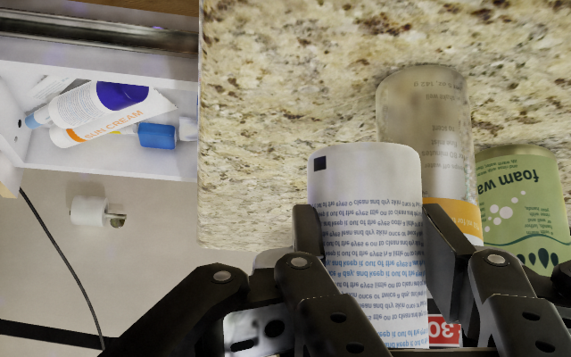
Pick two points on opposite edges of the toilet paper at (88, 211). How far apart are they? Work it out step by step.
Real span ≈ 9.7 cm
Edges: (88, 225), (90, 196)
Apparent span = √((90 − 88)² + (225 − 196)²) = 29 px
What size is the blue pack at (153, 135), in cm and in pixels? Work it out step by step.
Real span ≈ 4.6 cm
Edges: (137, 134), (176, 138)
Apparent span = √((176 − 137)² + (138 − 134)²) = 39 px
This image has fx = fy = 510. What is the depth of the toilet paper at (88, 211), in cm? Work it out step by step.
Depth = focal length × real span / apparent span = 510 × 9.7 / 29 = 170.6 cm
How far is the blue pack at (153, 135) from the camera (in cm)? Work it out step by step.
Depth = focal length × real span / apparent span = 510 × 4.6 / 39 = 60.2 cm
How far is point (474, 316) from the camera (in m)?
0.128
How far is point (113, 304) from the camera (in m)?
1.703
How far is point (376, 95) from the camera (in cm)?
30.1
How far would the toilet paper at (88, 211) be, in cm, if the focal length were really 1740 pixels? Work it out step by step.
Depth = focal length × real span / apparent span = 1740 × 9.7 / 29 = 582.0 cm
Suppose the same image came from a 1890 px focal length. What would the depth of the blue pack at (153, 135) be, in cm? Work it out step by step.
Depth = focal length × real span / apparent span = 1890 × 4.6 / 39 = 222.9 cm
